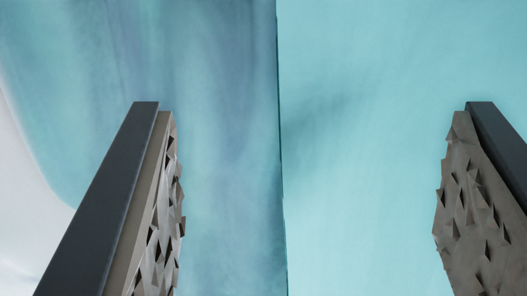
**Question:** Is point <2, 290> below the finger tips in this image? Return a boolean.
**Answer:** True.

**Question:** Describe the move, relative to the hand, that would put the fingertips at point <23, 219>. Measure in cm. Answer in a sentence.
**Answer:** The move that takes the tool tip to point <23, 219>, in its own frame, is 9.1 cm to the left, 7.8 cm down and 8.8 cm forward.

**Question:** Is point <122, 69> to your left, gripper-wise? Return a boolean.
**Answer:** True

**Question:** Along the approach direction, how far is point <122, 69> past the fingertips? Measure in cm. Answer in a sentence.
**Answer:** The approach depth from the fingertips to point <122, 69> is about 4.0 cm.

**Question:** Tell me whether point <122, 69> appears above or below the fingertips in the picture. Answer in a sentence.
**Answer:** In the picture, point <122, 69> is above the fingertips.

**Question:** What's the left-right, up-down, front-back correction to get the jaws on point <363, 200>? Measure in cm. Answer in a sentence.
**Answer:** Expressed in the hand's own frame, the displacement to point <363, 200> is 1.3 cm to the right, 1.8 cm down and 1.8 cm forward.

